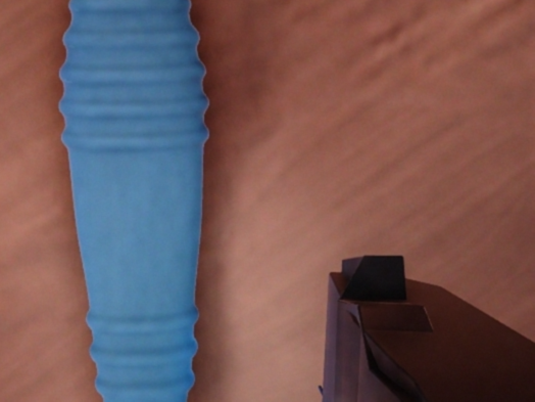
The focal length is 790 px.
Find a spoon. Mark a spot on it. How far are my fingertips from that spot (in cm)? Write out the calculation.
Where the fingertips would meet: pixel (160, 374), depth ≈ 9.1 cm
Spoon: pixel (138, 184), depth ≈ 12.8 cm
Ahead = object depth − fingertip depth = 12.8 − 9.1 = 3.7 cm
Right of the fingertips ≈ -0.6 cm
Down from the fingertips ≈ -2.3 cm
Distance = √(ahead² + right² + down²) = √(3.7² + (-0.6)² + (-2.3)²) = 4.4 cm
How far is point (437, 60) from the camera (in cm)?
13.6
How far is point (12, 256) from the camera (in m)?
0.14
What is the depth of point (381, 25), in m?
0.13
